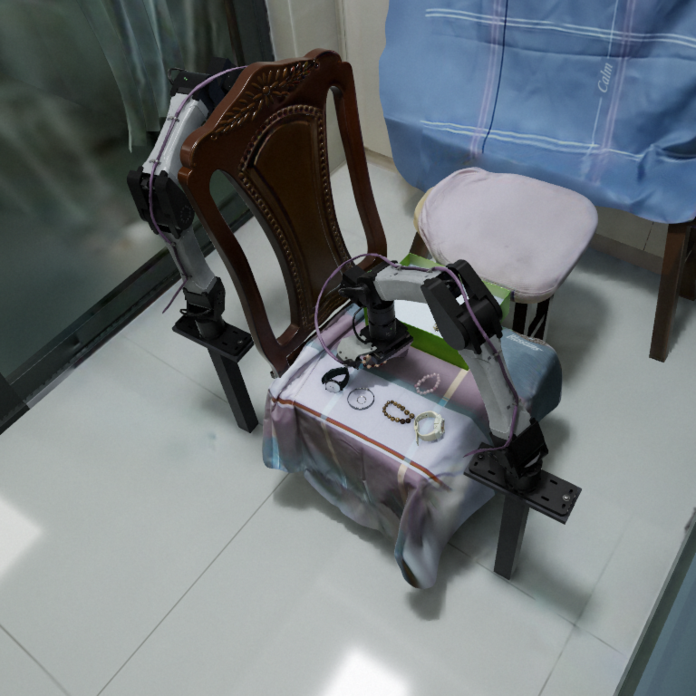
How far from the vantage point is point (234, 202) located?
96.76 inches

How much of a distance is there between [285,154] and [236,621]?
3.552 ft

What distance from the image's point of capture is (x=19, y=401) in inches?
80.50

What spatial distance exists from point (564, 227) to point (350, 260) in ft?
1.96

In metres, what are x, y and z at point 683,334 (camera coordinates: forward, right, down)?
(2.069, 1.016, -0.040)

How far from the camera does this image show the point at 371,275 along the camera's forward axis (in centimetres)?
129.8

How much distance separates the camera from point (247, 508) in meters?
1.81

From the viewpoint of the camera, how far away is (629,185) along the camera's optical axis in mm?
1810

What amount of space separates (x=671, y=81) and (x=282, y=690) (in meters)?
1.75

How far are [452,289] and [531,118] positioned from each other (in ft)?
3.52

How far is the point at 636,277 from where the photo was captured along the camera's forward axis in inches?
87.64

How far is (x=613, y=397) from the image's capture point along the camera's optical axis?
6.391ft

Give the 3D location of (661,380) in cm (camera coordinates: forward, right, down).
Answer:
(197.3, 90.3, 9.3)

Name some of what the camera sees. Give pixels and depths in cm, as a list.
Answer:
- cream watch [440,421]: 139.4 cm
- pink cushion [497,219]: 171.5 cm
- wooden chair [241,139]: 122.1 cm

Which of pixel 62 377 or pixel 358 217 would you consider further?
pixel 358 217

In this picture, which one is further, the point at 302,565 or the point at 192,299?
the point at 302,565

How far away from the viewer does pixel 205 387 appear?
81.72 inches

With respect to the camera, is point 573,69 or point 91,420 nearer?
point 573,69
